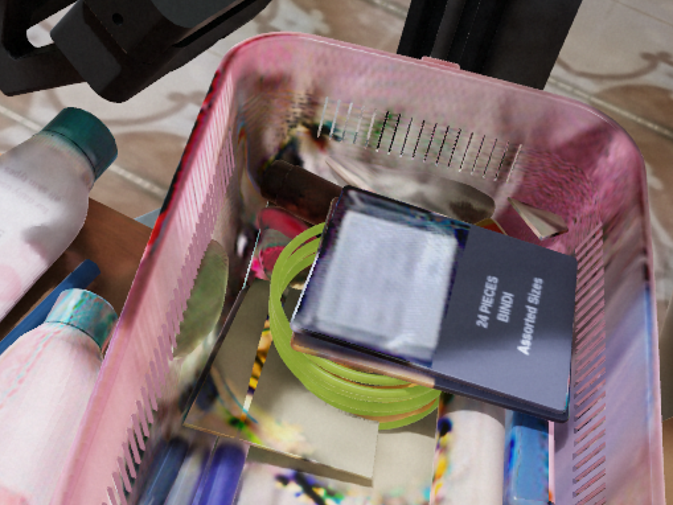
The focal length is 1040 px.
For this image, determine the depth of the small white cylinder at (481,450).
~309mm

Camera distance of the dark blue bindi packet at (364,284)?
~329mm

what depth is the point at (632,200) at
~343mm

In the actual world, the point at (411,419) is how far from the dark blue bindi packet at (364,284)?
~46mm

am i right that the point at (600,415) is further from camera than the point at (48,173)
No

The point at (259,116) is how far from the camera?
~377mm

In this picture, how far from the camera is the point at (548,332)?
~330mm

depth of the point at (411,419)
~333mm

